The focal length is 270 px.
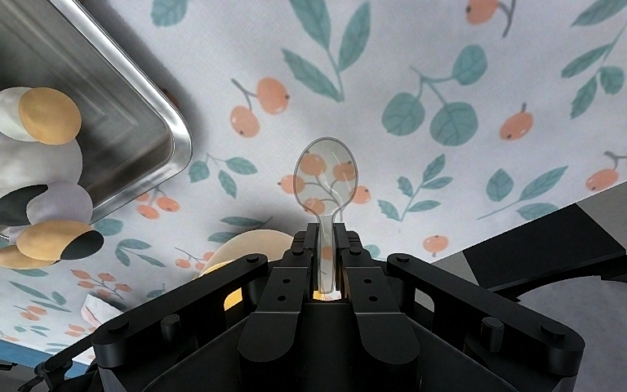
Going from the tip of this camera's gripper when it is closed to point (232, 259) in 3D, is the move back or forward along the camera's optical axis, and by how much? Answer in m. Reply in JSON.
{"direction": "forward", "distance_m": 0.056}

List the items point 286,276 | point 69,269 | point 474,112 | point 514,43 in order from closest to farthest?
1. point 286,276
2. point 514,43
3. point 474,112
4. point 69,269

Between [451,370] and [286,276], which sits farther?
[286,276]

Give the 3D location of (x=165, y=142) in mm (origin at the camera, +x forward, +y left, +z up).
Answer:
(204, 111, 40)

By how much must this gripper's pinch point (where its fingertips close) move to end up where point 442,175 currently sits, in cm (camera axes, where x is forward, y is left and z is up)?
(6.8, -9.8, 4.3)

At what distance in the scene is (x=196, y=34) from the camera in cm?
16.3

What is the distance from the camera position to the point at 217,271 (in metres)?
0.103

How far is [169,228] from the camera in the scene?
273mm

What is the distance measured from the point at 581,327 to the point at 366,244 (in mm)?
222

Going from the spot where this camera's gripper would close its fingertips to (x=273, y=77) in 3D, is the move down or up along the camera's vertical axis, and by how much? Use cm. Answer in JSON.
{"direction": "up", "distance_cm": 10.4}

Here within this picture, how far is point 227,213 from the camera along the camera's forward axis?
258mm

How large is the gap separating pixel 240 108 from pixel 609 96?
0.812 ft

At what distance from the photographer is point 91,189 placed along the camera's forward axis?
0.776 feet

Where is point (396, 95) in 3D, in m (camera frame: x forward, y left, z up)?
(0.183, -0.056, 0.068)

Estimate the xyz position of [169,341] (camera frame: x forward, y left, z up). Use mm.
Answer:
(76, 40, -41)

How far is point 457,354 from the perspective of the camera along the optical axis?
6.5 centimetres

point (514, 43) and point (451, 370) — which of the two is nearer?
point (451, 370)

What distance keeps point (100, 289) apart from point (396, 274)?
401 mm

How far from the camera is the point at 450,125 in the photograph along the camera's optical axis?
19.6 cm

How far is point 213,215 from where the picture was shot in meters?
0.260

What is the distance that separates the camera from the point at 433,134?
201 millimetres

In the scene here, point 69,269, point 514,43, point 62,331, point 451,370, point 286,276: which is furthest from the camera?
point 62,331

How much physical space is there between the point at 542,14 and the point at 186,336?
9.14 inches

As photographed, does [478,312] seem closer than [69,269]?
Yes

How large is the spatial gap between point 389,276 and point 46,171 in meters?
0.217

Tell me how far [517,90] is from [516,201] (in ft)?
0.336

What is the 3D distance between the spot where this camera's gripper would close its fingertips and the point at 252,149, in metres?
0.102
